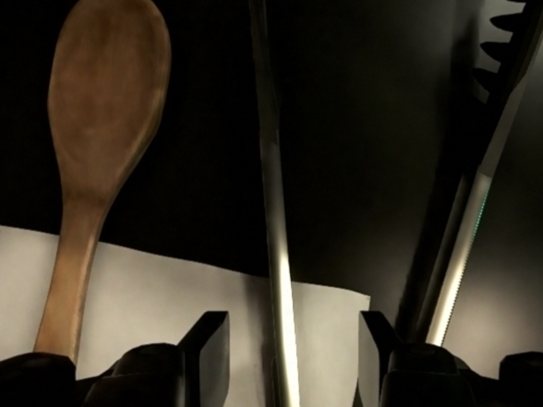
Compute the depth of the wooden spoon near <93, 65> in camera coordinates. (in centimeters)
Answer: approx. 20.1 cm
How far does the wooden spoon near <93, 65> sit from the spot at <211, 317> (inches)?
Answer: approx. 5.0 in
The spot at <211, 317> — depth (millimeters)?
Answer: approx. 128 mm
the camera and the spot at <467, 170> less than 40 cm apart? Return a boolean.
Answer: true
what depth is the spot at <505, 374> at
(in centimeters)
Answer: approx. 8.1 cm
